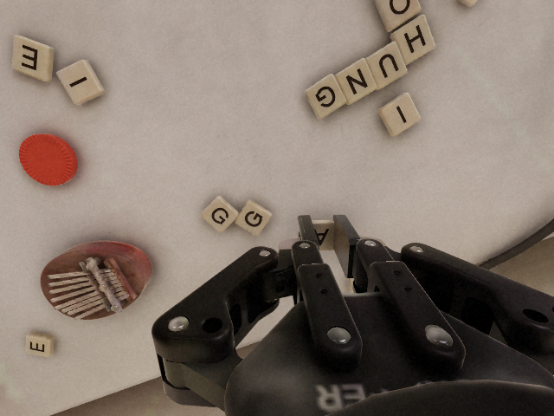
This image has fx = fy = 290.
Q: From where this photo was taken, how far away is the brown kalimba at (x=70, y=281)?
A: 18.5cm
Q: How much distance lies between the red disc at (x=44, y=165) and the brown kalimba at (x=70, y=281), point to point?
A: 7.5cm
Q: Work out how far the red disc at (x=44, y=165) is from the camera's viewpoint.
A: 18.0cm
Q: does the spot at pixel (x=150, y=390) sit further than 15cm away from the lens
Write 1 for yes and 0 for no.
A: 1
